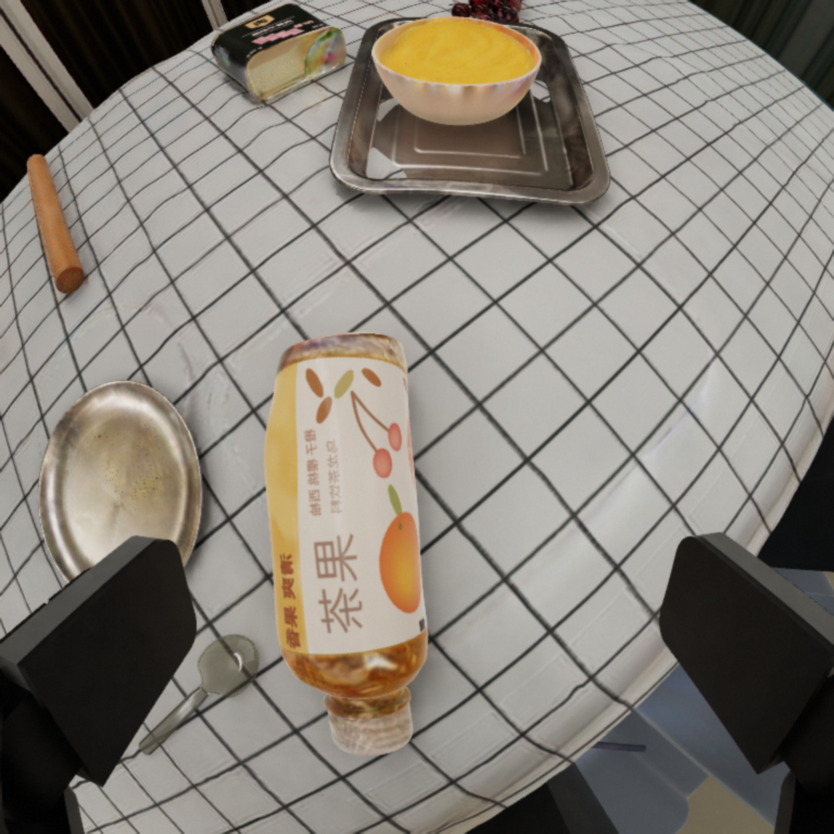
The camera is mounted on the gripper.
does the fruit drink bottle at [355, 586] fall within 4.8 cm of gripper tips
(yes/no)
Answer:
No
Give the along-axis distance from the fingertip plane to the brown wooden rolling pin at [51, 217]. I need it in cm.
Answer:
About 20.7 cm.
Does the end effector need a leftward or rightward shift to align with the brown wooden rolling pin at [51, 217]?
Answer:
Should be left.
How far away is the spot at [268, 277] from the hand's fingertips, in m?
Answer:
It's 0.226 m.
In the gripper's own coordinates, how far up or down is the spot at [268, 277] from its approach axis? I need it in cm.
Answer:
Shift 7.9 cm up.
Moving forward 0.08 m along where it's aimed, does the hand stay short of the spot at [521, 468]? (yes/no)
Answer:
Yes
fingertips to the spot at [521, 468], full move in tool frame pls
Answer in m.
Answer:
It's 0.051 m right, 0.025 m down and 0.142 m forward in the gripper's frame.
